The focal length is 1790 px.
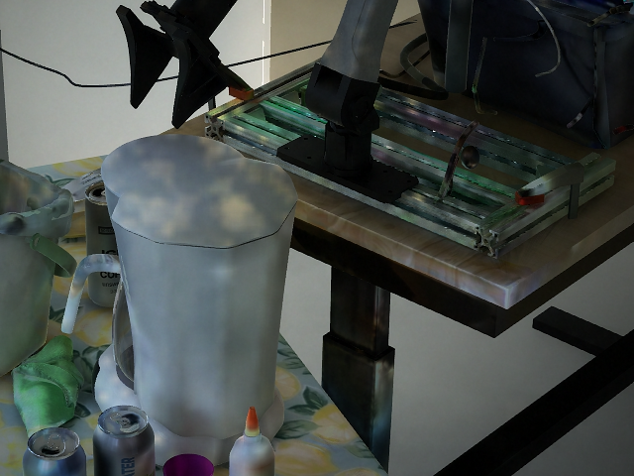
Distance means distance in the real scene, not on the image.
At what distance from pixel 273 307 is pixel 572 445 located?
1.497 metres

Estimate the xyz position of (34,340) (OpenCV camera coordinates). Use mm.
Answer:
(-342, 124, 2165)

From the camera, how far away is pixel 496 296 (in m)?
2.239

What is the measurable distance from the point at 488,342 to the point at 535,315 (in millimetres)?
149

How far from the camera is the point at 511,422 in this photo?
3064 millimetres

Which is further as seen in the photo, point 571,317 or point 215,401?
point 571,317

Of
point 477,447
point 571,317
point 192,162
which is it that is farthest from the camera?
point 571,317

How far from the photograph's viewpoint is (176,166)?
76.34 inches

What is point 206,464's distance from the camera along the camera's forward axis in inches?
75.96

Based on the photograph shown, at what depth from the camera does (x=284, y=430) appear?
6.782 ft

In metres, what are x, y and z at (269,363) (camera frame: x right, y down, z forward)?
(-0.053, 0.140, 2.000)

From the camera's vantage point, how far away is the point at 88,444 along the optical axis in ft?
6.663

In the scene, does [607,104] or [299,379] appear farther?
[607,104]

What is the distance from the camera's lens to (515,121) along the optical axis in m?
2.631

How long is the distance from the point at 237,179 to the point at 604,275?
2.074 m

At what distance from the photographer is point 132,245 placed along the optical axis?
1870 millimetres

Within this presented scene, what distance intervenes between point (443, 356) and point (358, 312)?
113.4cm
